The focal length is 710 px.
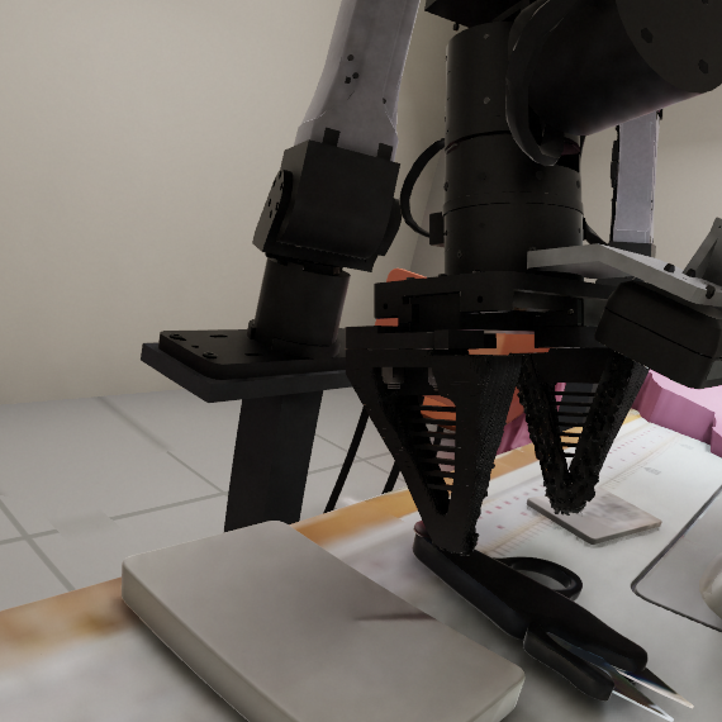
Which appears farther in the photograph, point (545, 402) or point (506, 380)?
point (545, 402)

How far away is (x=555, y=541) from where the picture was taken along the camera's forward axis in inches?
12.60

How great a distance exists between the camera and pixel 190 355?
0.447 m

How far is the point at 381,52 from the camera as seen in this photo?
17.71 inches

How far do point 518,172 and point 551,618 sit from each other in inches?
6.40

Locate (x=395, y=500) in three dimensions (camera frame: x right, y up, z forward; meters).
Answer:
(0.015, -0.066, 0.333)

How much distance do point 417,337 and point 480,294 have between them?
25 mm

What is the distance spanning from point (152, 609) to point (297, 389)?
11.53 inches

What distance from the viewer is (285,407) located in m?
0.513

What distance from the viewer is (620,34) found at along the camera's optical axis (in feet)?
0.609

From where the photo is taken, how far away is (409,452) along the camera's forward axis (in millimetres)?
259

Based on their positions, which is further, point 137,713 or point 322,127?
point 322,127

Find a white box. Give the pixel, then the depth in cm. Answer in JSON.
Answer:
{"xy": [414, 685], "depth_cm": 18.2}

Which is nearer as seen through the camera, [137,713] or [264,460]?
[137,713]

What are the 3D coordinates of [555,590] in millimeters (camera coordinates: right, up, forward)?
(71, -88, 255)

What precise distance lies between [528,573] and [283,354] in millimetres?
258

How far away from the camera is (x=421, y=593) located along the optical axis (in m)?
0.257

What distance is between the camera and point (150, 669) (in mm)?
186

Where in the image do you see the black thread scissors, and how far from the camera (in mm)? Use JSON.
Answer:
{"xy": [531, 617], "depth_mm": 231}
